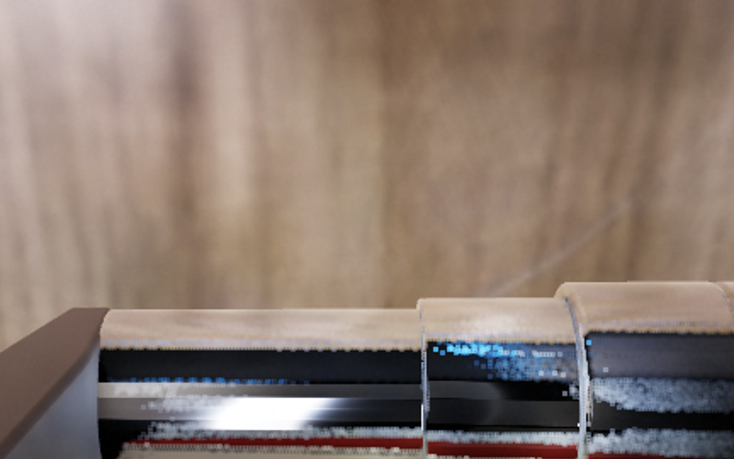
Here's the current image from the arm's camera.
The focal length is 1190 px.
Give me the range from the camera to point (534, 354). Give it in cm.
Estimated at 9.7cm.
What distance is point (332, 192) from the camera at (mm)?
I'd say 159mm.
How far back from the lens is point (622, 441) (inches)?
That's 3.8in.
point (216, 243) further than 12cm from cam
Yes
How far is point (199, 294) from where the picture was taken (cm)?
I'd say 16.5cm.
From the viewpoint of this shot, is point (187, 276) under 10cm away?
No
